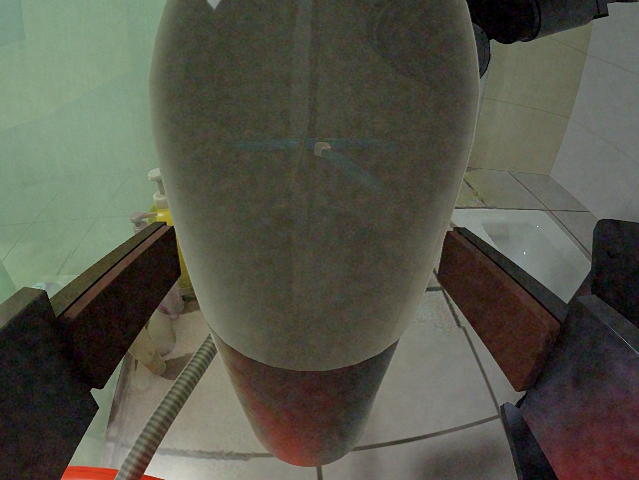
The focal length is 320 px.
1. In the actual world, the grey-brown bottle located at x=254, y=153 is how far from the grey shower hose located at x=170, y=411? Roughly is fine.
17 centimetres
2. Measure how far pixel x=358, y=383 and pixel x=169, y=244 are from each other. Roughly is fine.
6 centimetres
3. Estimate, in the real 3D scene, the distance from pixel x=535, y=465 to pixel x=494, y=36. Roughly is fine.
48 centimetres
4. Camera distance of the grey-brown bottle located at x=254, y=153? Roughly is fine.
3 centimetres
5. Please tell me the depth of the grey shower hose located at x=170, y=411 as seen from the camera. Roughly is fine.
14 centimetres
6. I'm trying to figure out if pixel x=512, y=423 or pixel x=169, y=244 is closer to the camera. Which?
pixel x=169, y=244
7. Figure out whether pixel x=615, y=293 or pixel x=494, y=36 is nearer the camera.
pixel x=615, y=293
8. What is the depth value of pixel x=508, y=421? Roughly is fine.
28 centimetres
